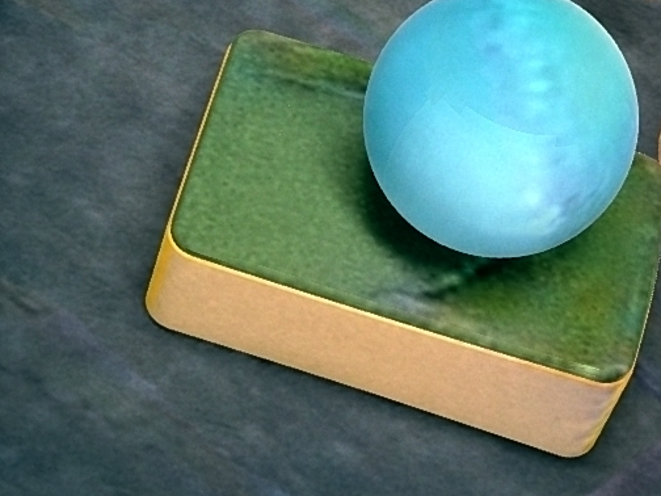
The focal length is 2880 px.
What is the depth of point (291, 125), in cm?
66.2
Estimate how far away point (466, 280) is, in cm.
64.6
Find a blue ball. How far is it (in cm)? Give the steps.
Location: (510, 156)
Endpoints: (363, 119), (638, 119)
Size in the image = 638 − 363 = 275 px
Actual size ≈ 6.0 cm
Depth = focal length × actual size ÷ size in the image = 2880 × 6.0 ÷ 275 = 62.8 cm
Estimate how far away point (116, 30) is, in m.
0.710
